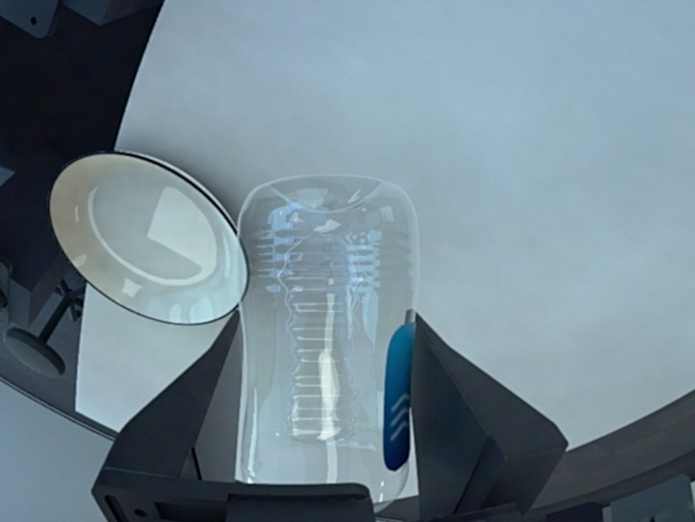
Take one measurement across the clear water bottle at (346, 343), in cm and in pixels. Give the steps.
Actual span ≈ 5.4 cm
Edge pixels: (244, 343), (413, 343)
Span in pixels = 413 - 244 = 169 px
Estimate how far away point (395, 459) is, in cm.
11.2
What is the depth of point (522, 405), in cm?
8.8
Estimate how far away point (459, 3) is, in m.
0.159
